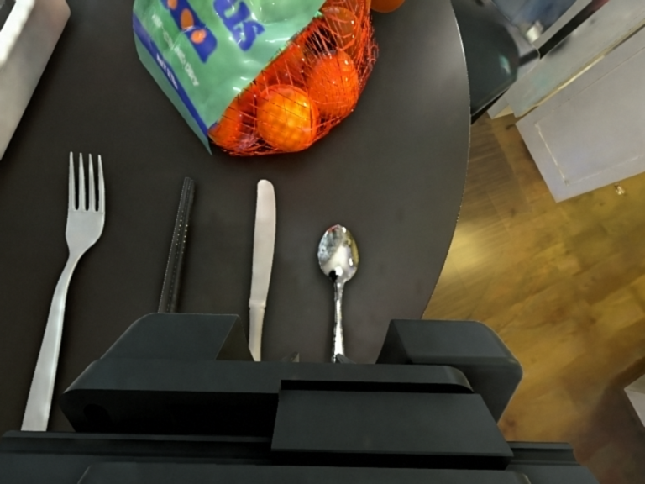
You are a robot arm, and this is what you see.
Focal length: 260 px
Fingers up or down in cam image for the spoon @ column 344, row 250: Up
EE-frame vertical error the fork @ column 77, row 239: Up by 0.047 metres
gripper aim correction toward the chopstick @ column 183, row 236: Left by 0.106 metres; up by 0.044 metres
the spoon offset from gripper (L/R): Right by 0.021 metres
the knife @ column 259, row 257 distance along gripper axis: 0.075 metres
